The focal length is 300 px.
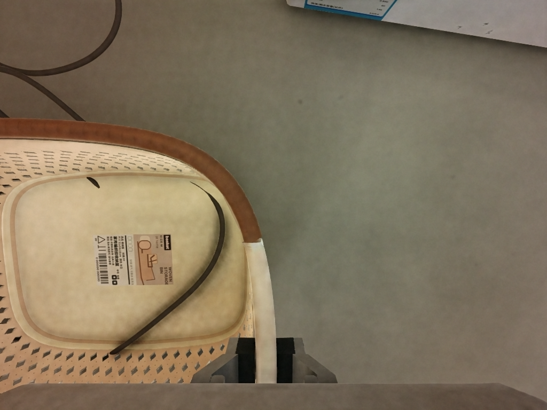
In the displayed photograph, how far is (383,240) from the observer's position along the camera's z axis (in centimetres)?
31.1

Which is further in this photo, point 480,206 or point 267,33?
point 480,206

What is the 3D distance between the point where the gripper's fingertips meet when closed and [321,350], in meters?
0.191

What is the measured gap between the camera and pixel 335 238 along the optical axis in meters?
0.311

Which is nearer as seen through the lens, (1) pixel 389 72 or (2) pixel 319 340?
(1) pixel 389 72

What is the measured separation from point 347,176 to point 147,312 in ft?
0.816

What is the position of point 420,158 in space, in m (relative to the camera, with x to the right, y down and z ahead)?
(0.148, -0.047, 0.299)

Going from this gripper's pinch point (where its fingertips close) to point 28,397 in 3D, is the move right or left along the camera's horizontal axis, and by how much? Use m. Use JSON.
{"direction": "left", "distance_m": 0.082}

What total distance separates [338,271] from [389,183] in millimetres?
105

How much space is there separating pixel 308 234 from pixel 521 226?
0.221 metres

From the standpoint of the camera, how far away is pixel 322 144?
0.297 m

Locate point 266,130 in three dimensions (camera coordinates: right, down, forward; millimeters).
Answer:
(-7, -74, 295)

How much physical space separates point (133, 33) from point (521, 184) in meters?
0.410

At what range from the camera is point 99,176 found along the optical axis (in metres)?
0.296

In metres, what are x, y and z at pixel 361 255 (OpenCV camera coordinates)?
(0.092, 0.054, 0.314)

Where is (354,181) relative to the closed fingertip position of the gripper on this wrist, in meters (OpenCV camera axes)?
(0.086, -0.103, 0.138)

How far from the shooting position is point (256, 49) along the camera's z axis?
0.285m

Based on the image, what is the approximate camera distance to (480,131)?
0.296 meters

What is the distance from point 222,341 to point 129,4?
0.340 meters

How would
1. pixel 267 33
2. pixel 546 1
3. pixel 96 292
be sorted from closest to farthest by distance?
pixel 546 1, pixel 267 33, pixel 96 292

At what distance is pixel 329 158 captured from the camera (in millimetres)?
299

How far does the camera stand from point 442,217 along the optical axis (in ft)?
1.010

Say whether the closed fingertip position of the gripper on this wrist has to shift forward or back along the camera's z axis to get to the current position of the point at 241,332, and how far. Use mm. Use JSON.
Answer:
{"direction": "forward", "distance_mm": 132}

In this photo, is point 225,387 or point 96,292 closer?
point 225,387

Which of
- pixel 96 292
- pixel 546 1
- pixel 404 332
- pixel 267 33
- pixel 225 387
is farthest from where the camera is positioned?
pixel 404 332

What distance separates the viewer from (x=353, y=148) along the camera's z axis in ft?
0.978

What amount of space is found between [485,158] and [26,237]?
18.58 inches
